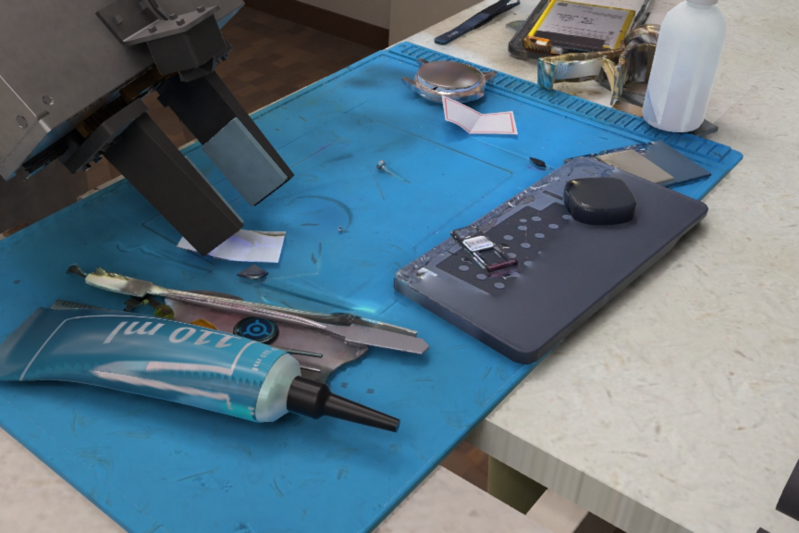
To grasp the translucent plastic bottle @ (676, 52), the gripper must open about 3.4 centimeters.
The grey phone chassis @ (515, 306) lies at roughly 41.0 centimeters from the camera.
The length of the translucent plastic bottle @ (676, 52) is about 7.2 centimeters.
Of the translucent plastic bottle @ (676, 52) and the sim tray, the more remote from the camera is the translucent plastic bottle.
